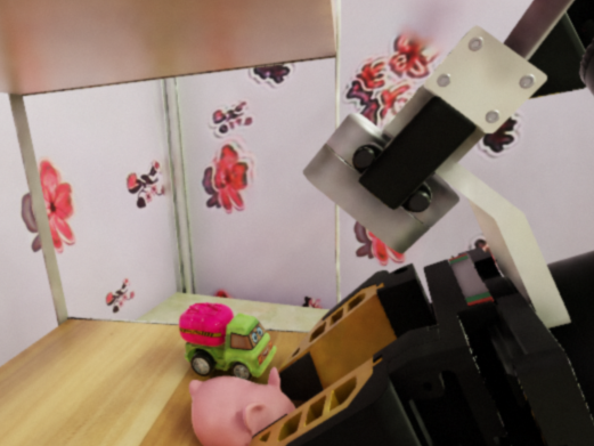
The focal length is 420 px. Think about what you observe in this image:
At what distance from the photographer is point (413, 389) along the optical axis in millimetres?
111

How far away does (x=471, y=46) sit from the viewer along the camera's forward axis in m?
0.110

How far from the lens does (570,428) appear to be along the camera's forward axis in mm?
101

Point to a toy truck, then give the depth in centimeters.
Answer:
(218,343), 21.7 centimeters

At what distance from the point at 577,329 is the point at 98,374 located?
0.700 feet

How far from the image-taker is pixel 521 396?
0.349ft

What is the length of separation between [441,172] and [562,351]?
49mm

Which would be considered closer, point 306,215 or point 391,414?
point 391,414

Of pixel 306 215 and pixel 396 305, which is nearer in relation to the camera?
pixel 396 305

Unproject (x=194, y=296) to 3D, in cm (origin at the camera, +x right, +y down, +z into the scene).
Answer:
(-19.9, 14.0, 76.6)

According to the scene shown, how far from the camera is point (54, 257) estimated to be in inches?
10.98

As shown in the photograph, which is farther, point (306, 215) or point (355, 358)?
point (306, 215)

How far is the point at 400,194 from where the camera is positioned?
0.390 feet

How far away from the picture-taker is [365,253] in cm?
71.6

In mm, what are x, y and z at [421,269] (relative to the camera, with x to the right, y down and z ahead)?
(180, 77, 700)

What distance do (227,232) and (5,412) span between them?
59.8 cm

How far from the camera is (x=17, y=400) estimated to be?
0.189m

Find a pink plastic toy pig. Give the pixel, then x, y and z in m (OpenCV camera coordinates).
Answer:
[218,423], at (-0.031, 0.079, 0.155)

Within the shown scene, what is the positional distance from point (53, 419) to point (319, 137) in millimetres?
587
